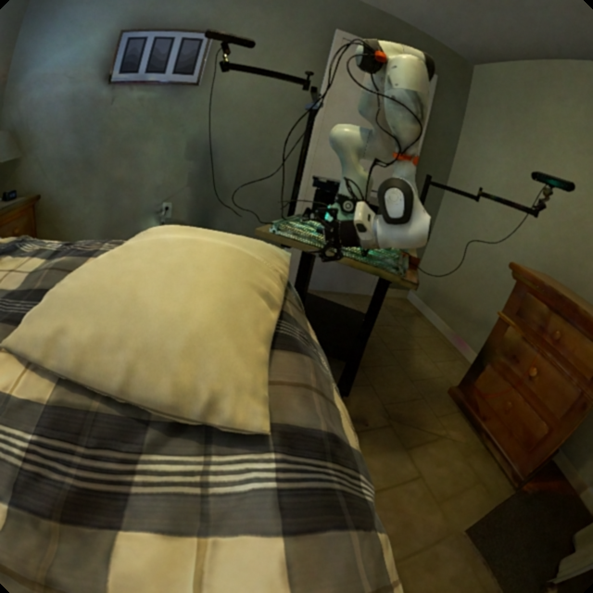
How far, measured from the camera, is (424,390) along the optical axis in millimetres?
1498

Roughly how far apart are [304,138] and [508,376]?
148.5 centimetres

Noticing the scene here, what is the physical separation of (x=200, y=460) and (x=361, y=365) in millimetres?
1449

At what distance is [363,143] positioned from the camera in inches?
31.58

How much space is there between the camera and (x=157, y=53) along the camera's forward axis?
121.2 centimetres

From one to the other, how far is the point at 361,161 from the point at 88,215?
207.2 cm

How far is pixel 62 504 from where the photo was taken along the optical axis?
0.159 meters

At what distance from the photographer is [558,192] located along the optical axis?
1.164m

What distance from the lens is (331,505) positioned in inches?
9.64

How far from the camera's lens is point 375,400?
1.365 metres

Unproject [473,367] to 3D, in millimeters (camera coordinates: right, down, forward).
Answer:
(973, 391, 1327)

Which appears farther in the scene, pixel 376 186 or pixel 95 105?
pixel 376 186

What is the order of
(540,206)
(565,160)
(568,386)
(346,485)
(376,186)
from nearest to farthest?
(346,485)
(540,206)
(568,386)
(565,160)
(376,186)

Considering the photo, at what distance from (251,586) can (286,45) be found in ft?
7.546

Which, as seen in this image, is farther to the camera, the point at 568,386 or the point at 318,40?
the point at 318,40

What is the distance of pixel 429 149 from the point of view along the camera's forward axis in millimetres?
1984

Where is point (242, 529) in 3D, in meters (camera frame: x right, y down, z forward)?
(-0.050, 0.215, 0.197)
